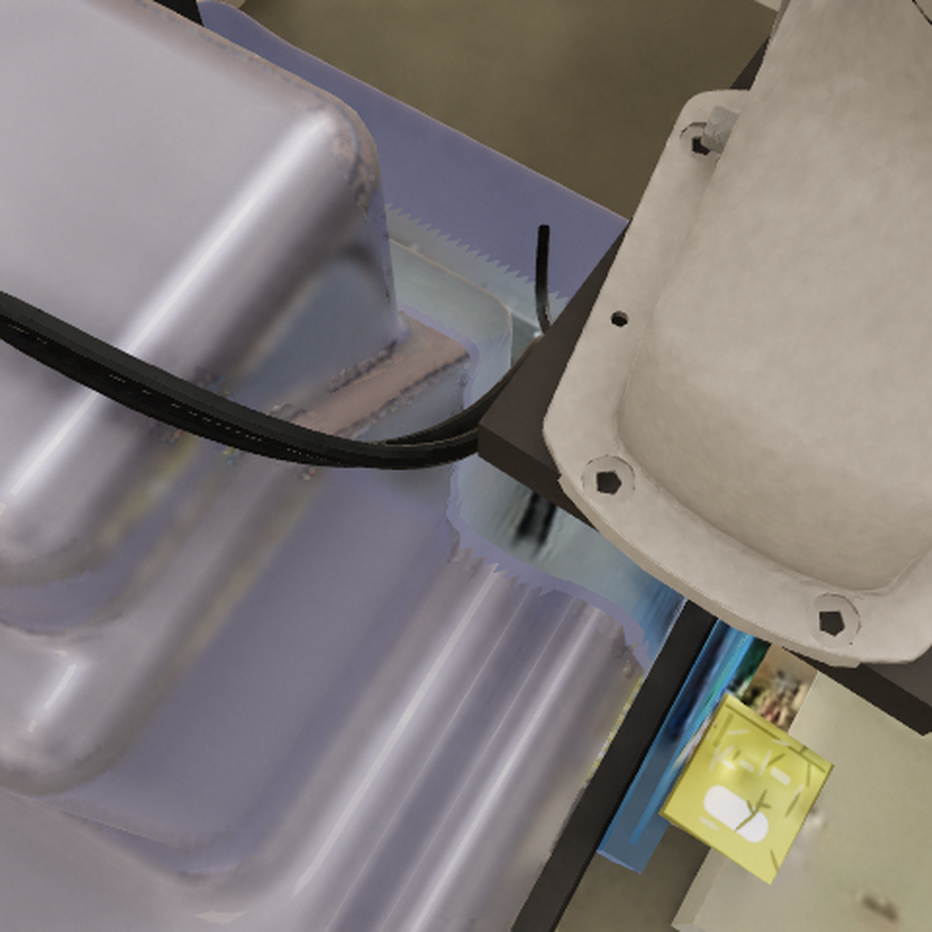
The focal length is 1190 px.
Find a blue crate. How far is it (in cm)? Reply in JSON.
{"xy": [624, 841], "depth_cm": 86.6}
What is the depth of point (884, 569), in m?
0.345
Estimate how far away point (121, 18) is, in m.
0.416
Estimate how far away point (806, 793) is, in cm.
87.9
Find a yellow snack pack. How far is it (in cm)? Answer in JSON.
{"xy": [725, 808], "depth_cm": 86.6}
